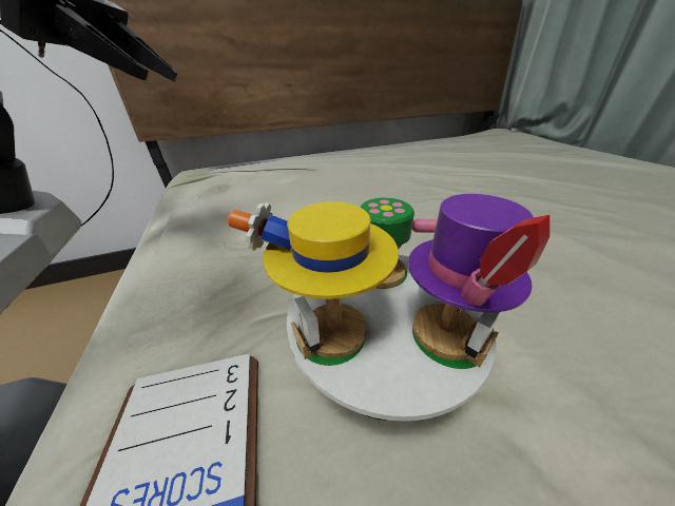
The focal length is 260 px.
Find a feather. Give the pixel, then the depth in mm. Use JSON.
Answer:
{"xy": [498, 261], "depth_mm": 115}

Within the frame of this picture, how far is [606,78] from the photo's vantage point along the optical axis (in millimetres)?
892

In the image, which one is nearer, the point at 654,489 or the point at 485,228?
the point at 485,228

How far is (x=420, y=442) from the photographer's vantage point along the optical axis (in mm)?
220

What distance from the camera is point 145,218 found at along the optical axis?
1047 millimetres

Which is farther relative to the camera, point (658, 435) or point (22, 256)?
point (22, 256)

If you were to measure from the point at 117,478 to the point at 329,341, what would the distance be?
0.20 metres

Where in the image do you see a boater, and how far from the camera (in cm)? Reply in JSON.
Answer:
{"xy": [293, 253], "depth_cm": 15.8}

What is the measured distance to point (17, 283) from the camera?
313mm

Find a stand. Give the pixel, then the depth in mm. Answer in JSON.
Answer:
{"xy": [441, 320], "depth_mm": 207}

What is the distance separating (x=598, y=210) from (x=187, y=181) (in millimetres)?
1054

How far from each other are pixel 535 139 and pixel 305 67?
96.6 centimetres

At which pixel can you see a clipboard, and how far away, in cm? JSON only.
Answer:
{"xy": [252, 438], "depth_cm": 22.1}

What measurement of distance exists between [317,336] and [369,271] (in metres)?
0.07

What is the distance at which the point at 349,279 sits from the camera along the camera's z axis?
5.67 inches

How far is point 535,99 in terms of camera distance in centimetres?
106.2

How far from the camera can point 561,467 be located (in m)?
0.20

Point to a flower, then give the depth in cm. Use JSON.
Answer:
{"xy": [239, 222], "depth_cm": 16.4}

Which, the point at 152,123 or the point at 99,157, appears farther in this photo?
the point at 99,157

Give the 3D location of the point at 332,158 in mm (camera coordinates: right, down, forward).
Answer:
(-17, -347, 947)

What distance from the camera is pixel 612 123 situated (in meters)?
0.90

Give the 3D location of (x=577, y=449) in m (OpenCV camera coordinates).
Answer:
(0.198, 0.162, 0.212)
